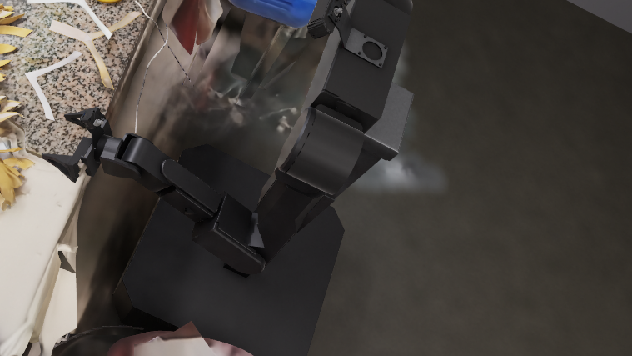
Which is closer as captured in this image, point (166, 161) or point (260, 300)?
point (166, 161)

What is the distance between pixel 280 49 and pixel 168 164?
3.555 ft

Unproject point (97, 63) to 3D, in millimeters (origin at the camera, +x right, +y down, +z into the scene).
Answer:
(-517, -270, 1502)

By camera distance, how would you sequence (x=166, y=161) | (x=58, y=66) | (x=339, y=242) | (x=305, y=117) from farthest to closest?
(x=339, y=242) > (x=58, y=66) > (x=166, y=161) > (x=305, y=117)

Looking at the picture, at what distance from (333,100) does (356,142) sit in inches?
3.45

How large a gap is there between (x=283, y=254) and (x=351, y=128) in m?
1.037

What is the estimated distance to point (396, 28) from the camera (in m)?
1.238

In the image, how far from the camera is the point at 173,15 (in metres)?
1.798

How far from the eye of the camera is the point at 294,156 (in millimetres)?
1063

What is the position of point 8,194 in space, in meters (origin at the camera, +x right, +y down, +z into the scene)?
(-0.635, 0.033, 1.285)

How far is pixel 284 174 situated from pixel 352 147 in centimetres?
13.4

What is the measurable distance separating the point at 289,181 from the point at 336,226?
42.58 inches

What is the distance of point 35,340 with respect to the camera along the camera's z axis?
123.5 cm

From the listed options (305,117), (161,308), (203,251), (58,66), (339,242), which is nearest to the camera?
(305,117)

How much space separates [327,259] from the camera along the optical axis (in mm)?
2137

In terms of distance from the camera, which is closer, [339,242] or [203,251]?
[203,251]

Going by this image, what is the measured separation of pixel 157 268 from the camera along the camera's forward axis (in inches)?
73.85

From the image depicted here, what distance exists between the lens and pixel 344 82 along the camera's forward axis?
3.706ft

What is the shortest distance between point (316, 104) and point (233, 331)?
0.986 metres

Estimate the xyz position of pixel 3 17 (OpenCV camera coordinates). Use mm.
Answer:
(-707, -364, 1425)

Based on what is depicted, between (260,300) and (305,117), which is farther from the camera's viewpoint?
(260,300)

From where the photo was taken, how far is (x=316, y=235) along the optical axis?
2158 mm

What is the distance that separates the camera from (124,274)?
1.825m
